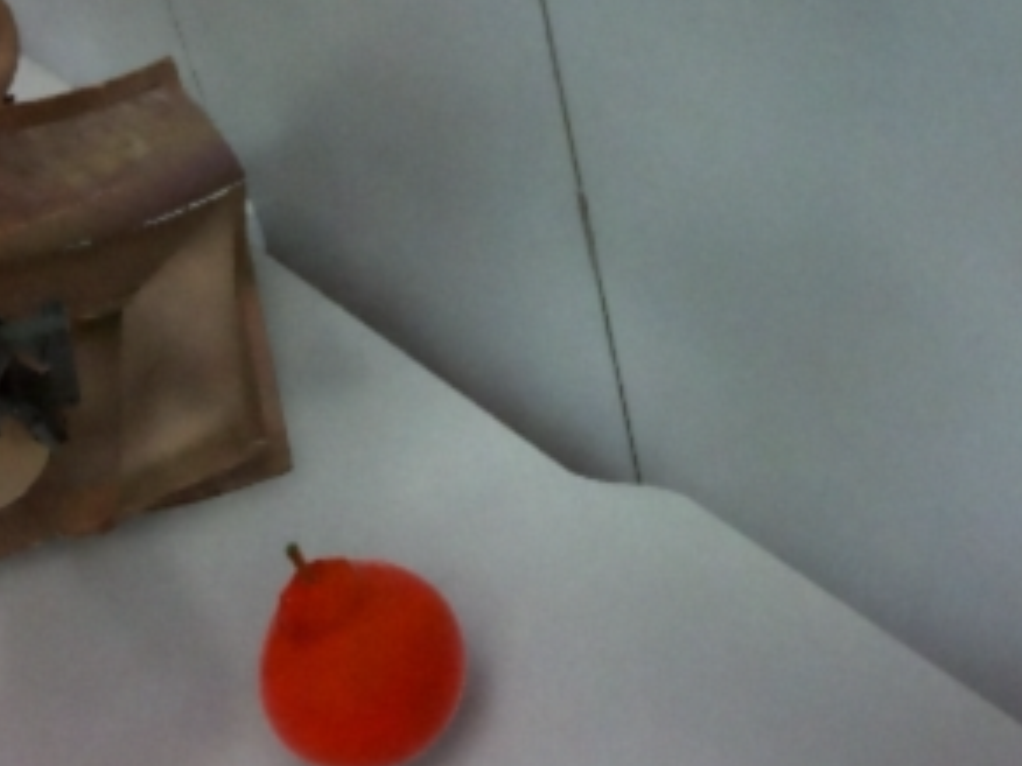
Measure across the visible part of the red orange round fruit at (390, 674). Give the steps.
True size: about 8.3 cm
Opposite edges: (263, 644), (461, 691)
Size in pixels = sqrt((461 - 263)^2 + (691 - 644)^2) = 204 px
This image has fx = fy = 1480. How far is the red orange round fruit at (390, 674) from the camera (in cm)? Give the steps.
Distance = focal length * true size / size in pixels = 1480 * 8.3 / 204 = 60.2 cm
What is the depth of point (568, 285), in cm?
68.4
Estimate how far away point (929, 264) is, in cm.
47.2
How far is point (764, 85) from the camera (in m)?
0.494
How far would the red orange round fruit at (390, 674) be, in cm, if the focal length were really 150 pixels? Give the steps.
Distance = focal length * true size / size in pixels = 150 * 8.3 / 204 = 6.1 cm
